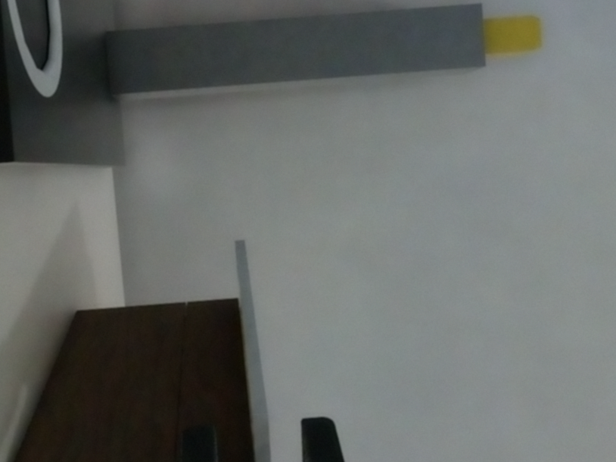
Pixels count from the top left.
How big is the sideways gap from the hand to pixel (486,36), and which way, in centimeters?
Approximately 13.2cm right.
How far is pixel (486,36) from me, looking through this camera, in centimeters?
Looks like 34.1cm.
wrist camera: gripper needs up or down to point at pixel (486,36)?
In the picture, up.
